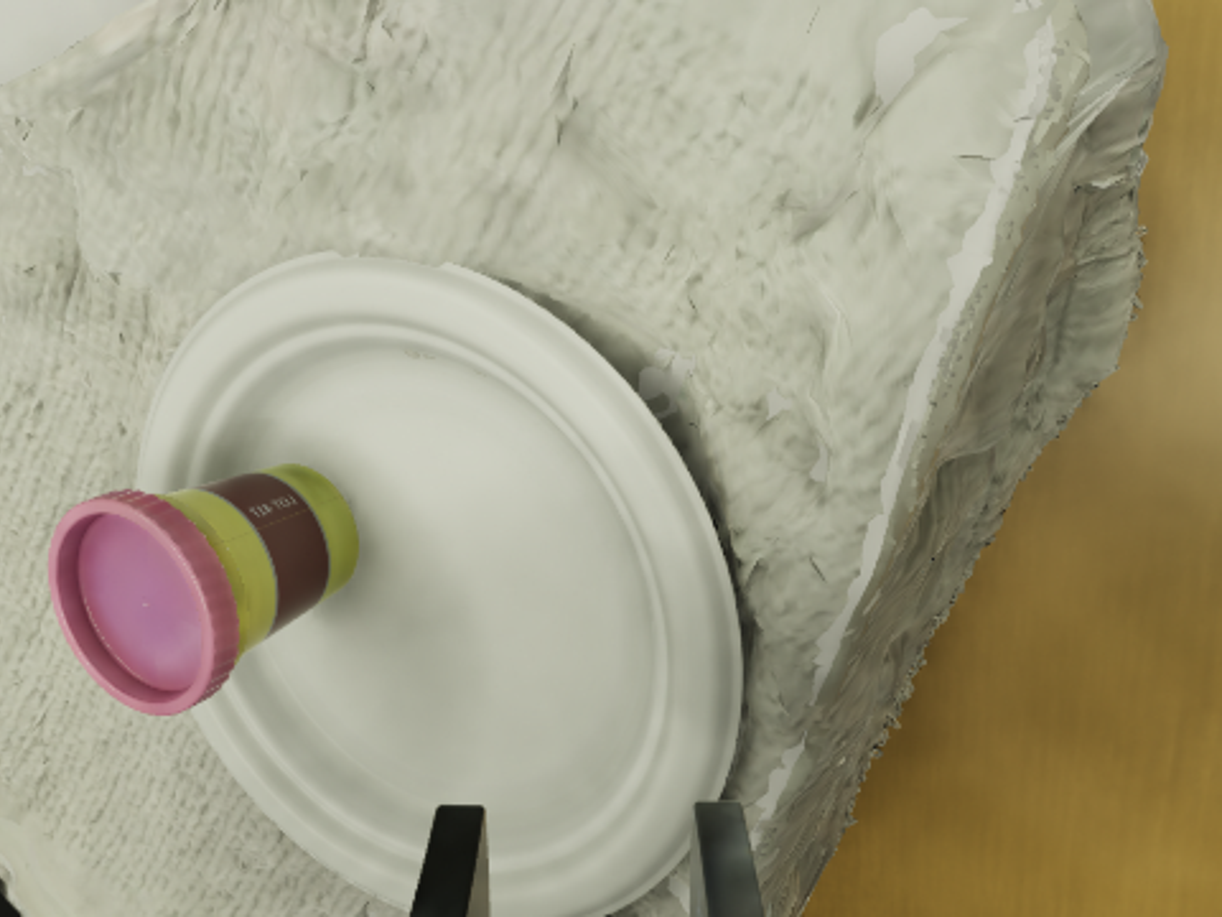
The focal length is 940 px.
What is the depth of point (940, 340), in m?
0.169
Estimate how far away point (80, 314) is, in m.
0.261
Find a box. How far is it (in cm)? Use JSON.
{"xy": [973, 284], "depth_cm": 16.5}
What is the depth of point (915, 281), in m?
0.166
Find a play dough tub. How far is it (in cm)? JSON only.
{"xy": [278, 576], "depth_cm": 21.5}
